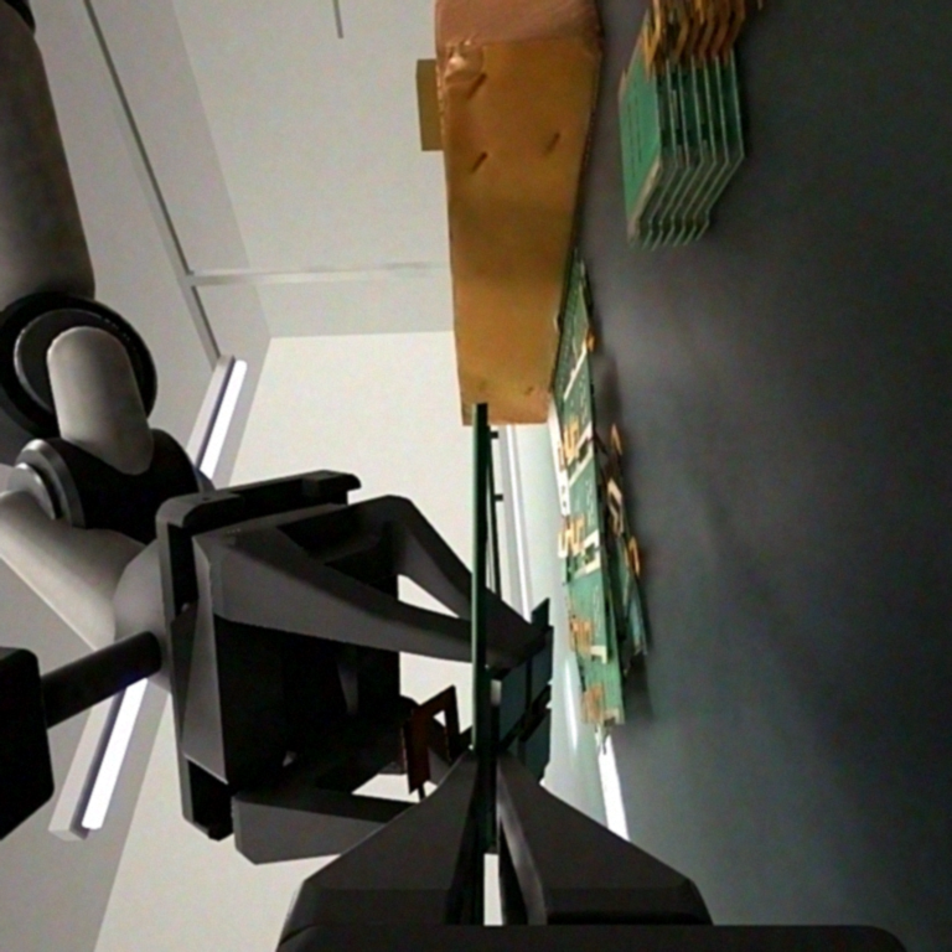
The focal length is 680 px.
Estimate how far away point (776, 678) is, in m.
0.174
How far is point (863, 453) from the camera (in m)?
0.132
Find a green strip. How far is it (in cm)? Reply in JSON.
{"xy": [477, 448], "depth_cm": 13.5}
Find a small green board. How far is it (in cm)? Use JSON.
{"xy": [657, 196], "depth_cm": 19.1}
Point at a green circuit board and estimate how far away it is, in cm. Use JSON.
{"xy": [584, 414], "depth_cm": 35.9}
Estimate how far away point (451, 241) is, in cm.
44.1
